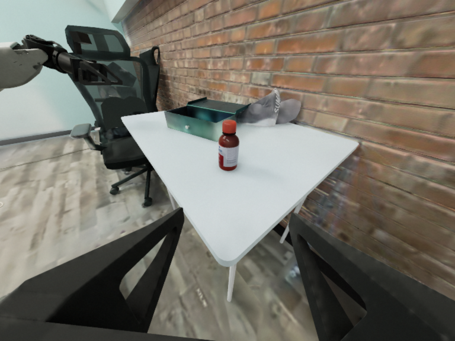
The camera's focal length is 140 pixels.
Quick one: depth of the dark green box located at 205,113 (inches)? about 22.5 in
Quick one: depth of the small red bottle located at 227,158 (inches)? about 12.1 in
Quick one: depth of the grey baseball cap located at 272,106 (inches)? about 21.5 in
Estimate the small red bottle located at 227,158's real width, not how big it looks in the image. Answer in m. about 0.044 m
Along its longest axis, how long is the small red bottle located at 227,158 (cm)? about 8.7 cm
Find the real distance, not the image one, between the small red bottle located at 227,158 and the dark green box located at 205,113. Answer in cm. about 34.6 cm
